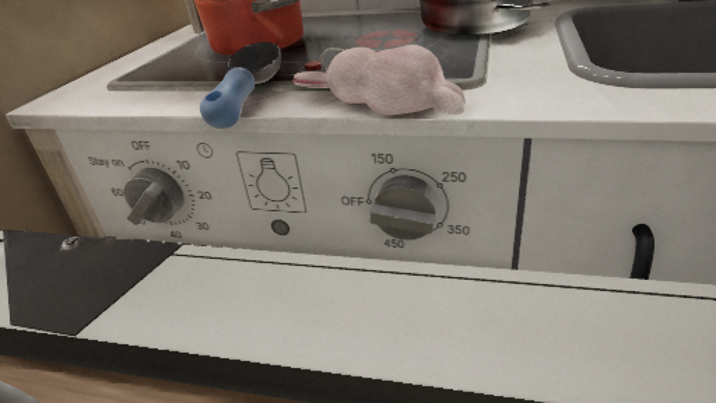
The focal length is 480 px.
How distant is the oven knob at (x=143, y=192) from the blue handled ladle at (x=251, y=62)? Tell me briefly.
116 mm
How distant is the point at (x=221, y=90) from the pink plush animal at (x=400, y=87)? Tell me briefly.
103 mm
How distant is the point at (x=596, y=252) from the point at (x=251, y=84)? Tell me briefly.
230 mm
How distant is the point at (x=178, y=91) from the point at (x=520, y=38)? Tell me briefly.
254 mm
How distant is the point at (x=6, y=266) from the point at (x=660, y=109)? Tell me briefly.
328 mm
Guess how far the oven knob at (x=143, y=192) is from the lens. Tell me briefly.
Somewhere near 332 mm.
Okay, the point at (x=251, y=84) versus the pink plush animal at (x=400, y=87): which one's closer to the camera? Tell me briefly.
That would be the pink plush animal at (x=400, y=87).
So is the blue handled ladle at (x=251, y=62) further from the camera than 200 mm, would you say?
yes
